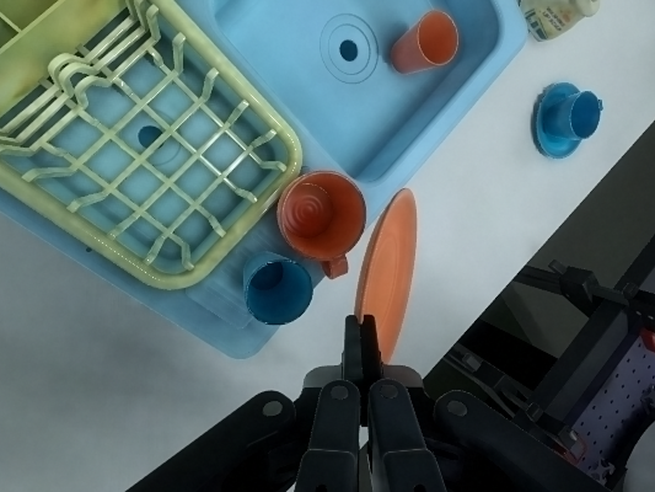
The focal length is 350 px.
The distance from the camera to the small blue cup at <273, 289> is 10.2 inches.
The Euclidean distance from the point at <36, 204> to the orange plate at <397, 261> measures 8.0 inches.
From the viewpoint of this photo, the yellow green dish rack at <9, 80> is 8.2 inches away.
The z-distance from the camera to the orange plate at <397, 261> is 8.0 inches.
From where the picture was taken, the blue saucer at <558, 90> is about 17.7 inches away.
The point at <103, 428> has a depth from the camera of 13.5 inches.
